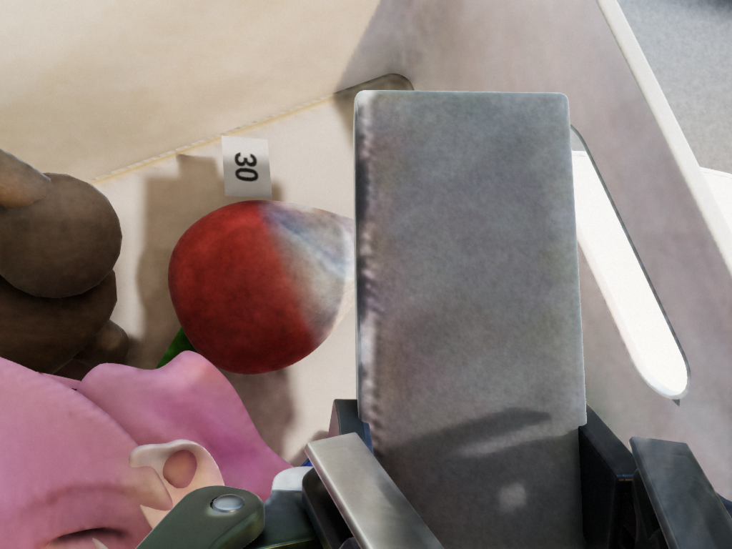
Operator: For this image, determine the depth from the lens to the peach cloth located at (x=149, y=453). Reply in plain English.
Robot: 20.5 centimeters or so.
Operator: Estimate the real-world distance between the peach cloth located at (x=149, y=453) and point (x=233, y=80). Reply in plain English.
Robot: Around 16.4 centimeters, point to point.
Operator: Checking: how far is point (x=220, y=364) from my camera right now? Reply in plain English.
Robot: Its depth is about 26.7 centimeters.
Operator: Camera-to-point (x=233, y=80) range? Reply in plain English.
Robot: Estimated at 28.8 centimeters.
